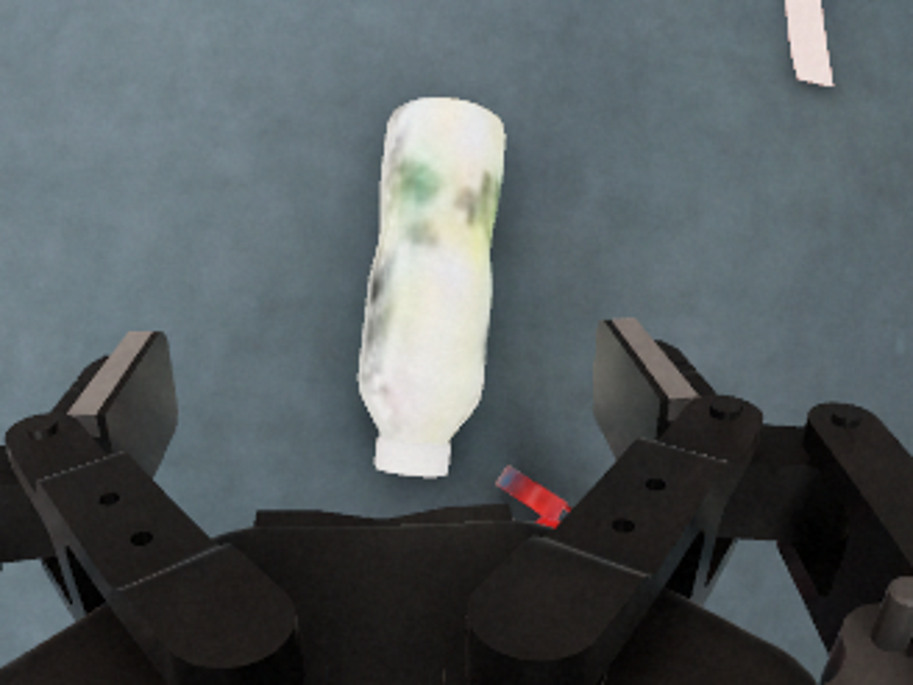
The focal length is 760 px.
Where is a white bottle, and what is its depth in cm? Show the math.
Pixel: (416, 238)
Endpoints: (414, 442), (447, 97)
Apparent size = sqrt((447 - 414)**2 + (442 - 97)**2) = 347 px
Real size ~ 10.3 cm
Depth = focal length * real size / apparent size = 760 * 10.3 / 347 = 22.6 cm
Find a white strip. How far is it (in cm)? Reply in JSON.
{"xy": [814, 62], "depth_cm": 28.2}
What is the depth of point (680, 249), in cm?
26.5
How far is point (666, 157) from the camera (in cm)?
27.1
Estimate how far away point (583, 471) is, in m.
0.247
